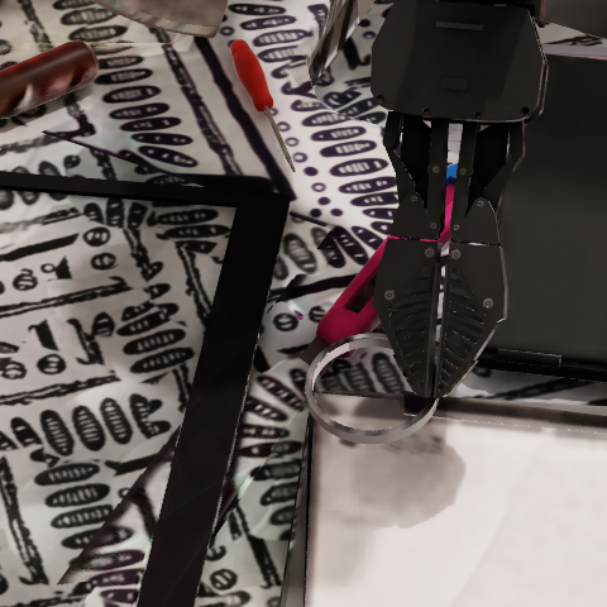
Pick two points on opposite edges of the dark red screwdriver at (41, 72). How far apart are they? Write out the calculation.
Physical span ≈ 2.6 cm
Endpoints: (34, 55), (53, 99)
Span in pixels = sqrt((53 - 34)^2 + (99 - 55)^2) = 48 px
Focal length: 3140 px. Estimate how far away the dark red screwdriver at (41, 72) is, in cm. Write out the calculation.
Distance = focal length * physical span / span in pixels = 3140 * 2.6 / 48 = 170.1 cm
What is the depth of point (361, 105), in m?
1.84
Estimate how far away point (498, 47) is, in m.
1.47
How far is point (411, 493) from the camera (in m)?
1.54
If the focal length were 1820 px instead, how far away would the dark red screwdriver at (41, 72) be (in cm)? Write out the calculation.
Distance = focal length * physical span / span in pixels = 1820 * 2.6 / 48 = 98.6 cm
